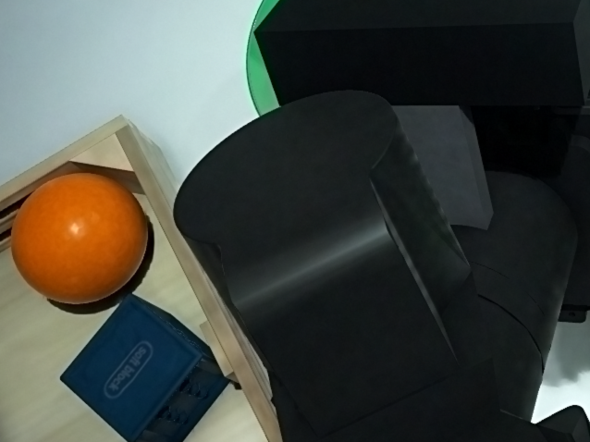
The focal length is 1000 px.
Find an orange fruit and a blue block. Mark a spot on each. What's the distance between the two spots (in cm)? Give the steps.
Orange fruit: at (83, 214), depth ≈ 52.3 cm
Blue block: at (174, 366), depth ≈ 50.0 cm
Gap in the image plane ≈ 9.2 cm
Depth gap = 52.3 − 50.0 = 2.3 cm
Distance = √(gap in the image plane² + depth gap²) = √(9.2² + 2.3²) = 9.5 cm
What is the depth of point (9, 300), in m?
0.58
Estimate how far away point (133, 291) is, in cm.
57.3
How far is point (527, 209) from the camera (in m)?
0.31
